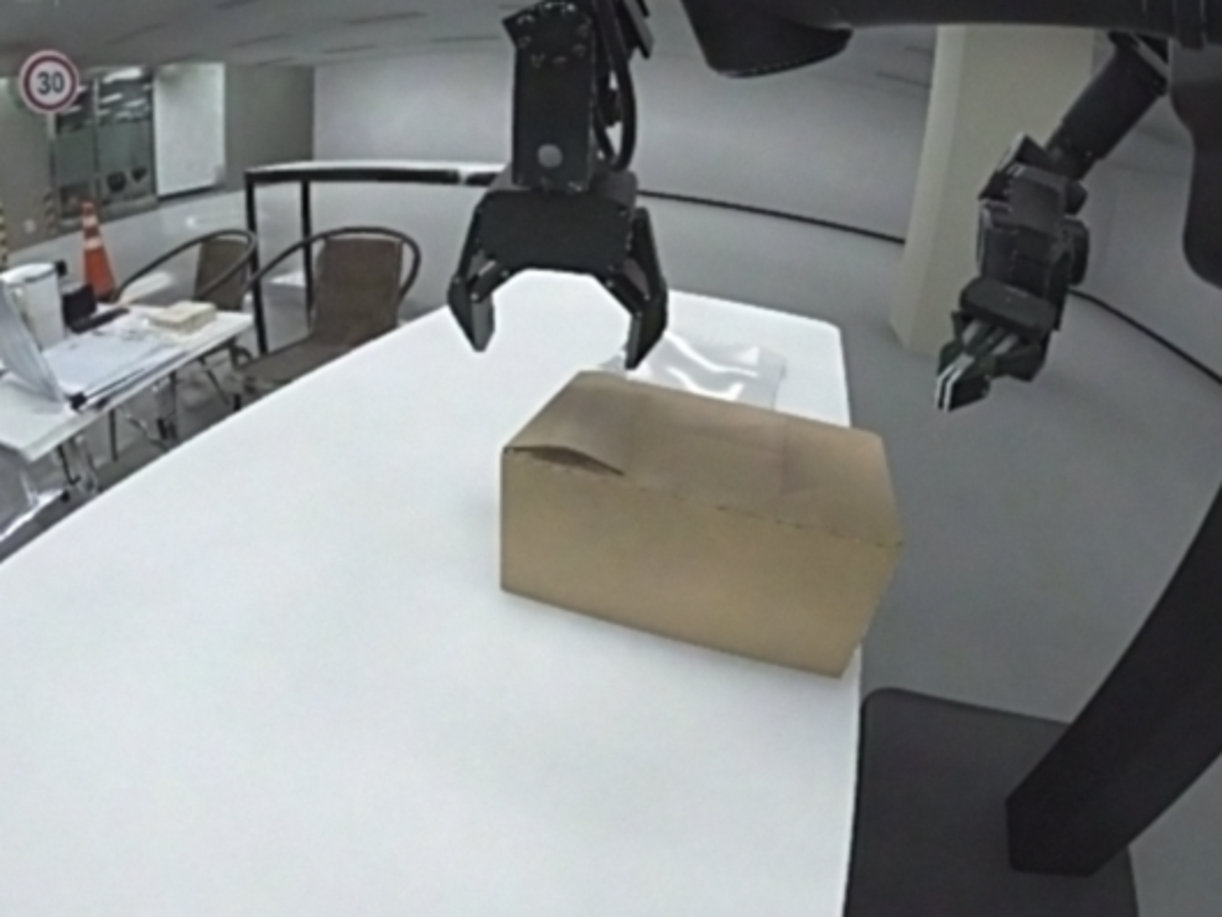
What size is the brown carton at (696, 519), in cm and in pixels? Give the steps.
Real span ≈ 21.8 cm
Edge pixels: (500, 474), (895, 565)
Span in the image = √((895 − 500)² + (565 − 474)²) = 405 px
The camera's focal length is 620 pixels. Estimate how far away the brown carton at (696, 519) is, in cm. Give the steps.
Depth = focal length × real span / span in the image = 620 × 21.8 / 405 = 33.4 cm
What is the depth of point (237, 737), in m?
0.263
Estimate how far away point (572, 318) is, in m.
0.905
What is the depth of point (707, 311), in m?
1.008
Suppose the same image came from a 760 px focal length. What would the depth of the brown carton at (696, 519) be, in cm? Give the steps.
Depth = focal length × real span / span in the image = 760 × 21.8 / 405 = 40.9 cm
